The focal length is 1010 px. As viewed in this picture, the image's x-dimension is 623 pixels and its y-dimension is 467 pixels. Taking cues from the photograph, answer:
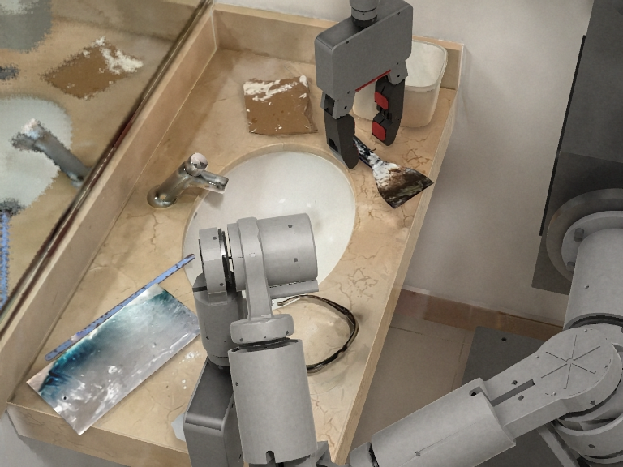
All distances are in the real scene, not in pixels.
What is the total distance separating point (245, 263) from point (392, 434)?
0.738 feet

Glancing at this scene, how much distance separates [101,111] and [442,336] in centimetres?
119.3

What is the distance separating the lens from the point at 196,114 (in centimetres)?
196.6

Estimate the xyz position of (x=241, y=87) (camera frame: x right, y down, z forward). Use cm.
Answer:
(-14.0, -29.2, 201.6)

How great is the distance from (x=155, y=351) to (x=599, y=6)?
0.833 meters

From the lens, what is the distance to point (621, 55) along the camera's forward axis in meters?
1.199

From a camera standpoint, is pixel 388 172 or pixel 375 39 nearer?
pixel 375 39

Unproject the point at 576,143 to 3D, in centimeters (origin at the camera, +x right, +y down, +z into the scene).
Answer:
(28.9, -9.8, 110.4)

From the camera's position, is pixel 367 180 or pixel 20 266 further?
pixel 367 180

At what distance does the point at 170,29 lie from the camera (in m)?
1.889

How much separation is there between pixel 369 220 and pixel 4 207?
0.629 m

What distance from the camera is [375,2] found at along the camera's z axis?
5.213 feet

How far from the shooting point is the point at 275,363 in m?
0.939

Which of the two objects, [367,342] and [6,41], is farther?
[367,342]

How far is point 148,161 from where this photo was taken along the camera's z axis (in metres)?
1.884

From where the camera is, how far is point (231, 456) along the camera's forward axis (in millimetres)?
1090

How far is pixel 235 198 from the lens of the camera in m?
1.919
